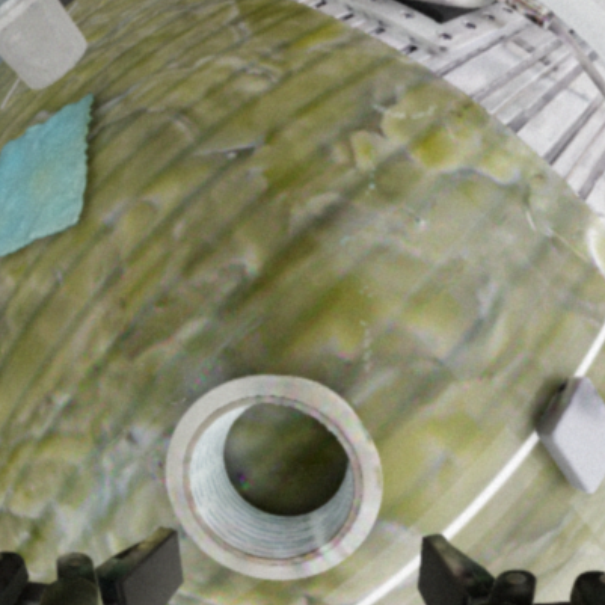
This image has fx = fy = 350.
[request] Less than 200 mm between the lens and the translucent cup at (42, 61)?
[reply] no
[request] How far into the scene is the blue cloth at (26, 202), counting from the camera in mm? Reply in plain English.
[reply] The range from the camera to the blue cloth at (26, 202) is 244 mm.
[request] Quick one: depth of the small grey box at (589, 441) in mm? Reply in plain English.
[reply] The small grey box at (589, 441) lies at roughly 153 mm from the camera.
